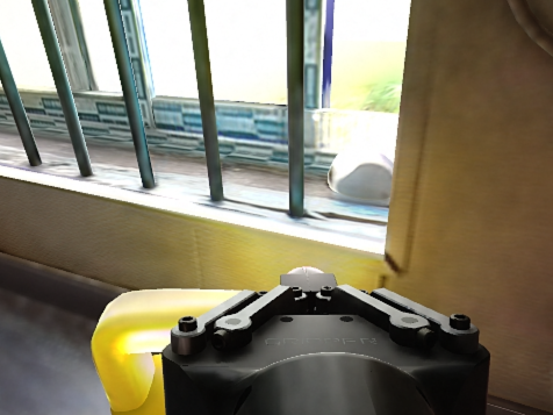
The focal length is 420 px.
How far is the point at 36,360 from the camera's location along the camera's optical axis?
0.495 metres

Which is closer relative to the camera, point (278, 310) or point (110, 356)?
point (278, 310)

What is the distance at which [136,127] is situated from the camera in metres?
0.432

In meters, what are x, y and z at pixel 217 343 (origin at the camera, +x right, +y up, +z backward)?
(-0.017, -0.039, -0.118)

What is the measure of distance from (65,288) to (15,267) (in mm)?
91

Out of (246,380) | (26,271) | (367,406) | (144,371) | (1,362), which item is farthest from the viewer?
(26,271)

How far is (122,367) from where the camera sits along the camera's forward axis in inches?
9.43

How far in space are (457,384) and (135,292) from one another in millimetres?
196

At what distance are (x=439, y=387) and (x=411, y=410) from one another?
0.032 metres

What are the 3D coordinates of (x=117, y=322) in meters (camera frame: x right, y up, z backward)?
(-0.088, -0.064, -0.229)

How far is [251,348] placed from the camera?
120 millimetres

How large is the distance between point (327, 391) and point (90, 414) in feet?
1.471

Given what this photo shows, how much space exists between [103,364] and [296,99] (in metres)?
0.243

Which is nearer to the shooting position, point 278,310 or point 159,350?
point 278,310

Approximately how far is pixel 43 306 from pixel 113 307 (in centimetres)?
42.1

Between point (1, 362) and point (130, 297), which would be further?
point (1, 362)

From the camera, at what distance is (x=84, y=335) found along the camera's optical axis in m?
0.530

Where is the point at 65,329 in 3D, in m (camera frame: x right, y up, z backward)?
(-0.278, -0.161, -0.540)

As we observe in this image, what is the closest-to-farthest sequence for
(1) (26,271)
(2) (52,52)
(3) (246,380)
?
(3) (246,380) → (2) (52,52) → (1) (26,271)

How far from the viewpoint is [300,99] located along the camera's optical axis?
0.353m

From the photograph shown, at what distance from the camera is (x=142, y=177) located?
0.460 m

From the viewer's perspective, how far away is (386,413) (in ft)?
0.238

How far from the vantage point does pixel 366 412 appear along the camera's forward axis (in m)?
0.072
